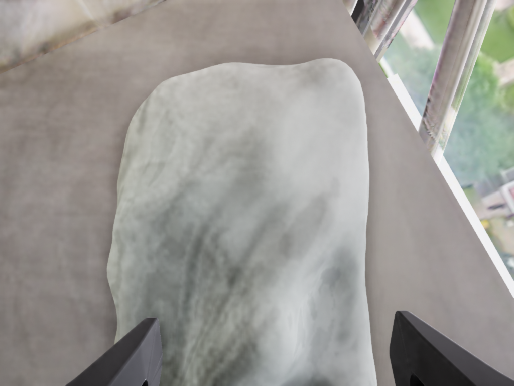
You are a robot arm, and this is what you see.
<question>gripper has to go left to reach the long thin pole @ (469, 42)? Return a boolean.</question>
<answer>false</answer>
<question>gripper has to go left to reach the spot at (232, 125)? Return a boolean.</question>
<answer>true</answer>
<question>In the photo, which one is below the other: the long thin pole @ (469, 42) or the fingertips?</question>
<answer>the fingertips</answer>
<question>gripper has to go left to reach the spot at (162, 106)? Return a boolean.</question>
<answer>true</answer>
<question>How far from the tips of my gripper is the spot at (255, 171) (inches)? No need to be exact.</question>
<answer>~2 inches</answer>
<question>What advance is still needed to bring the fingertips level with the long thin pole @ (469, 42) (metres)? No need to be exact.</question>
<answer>~0.24 metres</answer>
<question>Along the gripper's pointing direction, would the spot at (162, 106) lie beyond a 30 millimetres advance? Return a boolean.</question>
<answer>true</answer>
